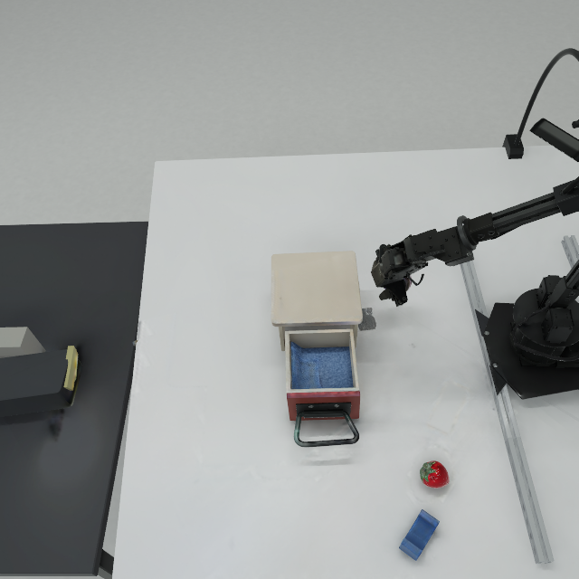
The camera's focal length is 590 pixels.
From the camera's viewpoint, the farther of the red strawberry at [431, 474] and the spot at pixel [384, 308] is the spot at pixel [384, 308].
Seen from the camera, of the blue block at [424, 526] and the beige drawer box at [313, 286] the further one is the beige drawer box.
Between the spot at pixel [243, 374] and the spot at pixel [242, 209], the one lying at greater depth is the spot at pixel [242, 209].
Checking the spot at pixel [474, 459] against the spot at pixel [379, 227], the farther from the camera turns out to be the spot at pixel [379, 227].
In camera coordinates, the spot at pixel [154, 239] has a depth of 124 cm.
The range from the camera to the spot at pixel [239, 344] is 108 cm.
